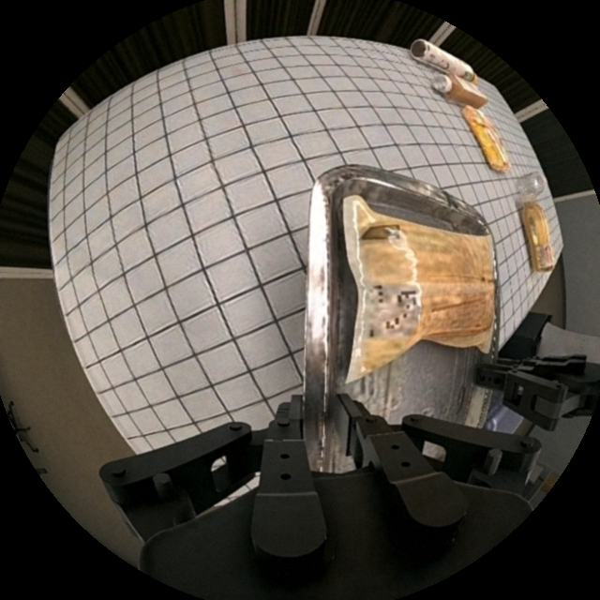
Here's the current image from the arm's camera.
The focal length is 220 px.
Query: What's the distance from my viewpoint to the wrapped bread packet at pixel <447, 276>?
Result: about 4.2 in
Query: What's the distance from my viewpoint to the yellow tea bottle at pixel <532, 219>?
Result: about 9.8 in
Query: What's the distance from my viewpoint to point <211, 176>?
Result: about 7.7 in
Query: What's the distance from my viewpoint to point <238, 265>?
Result: about 8.1 in
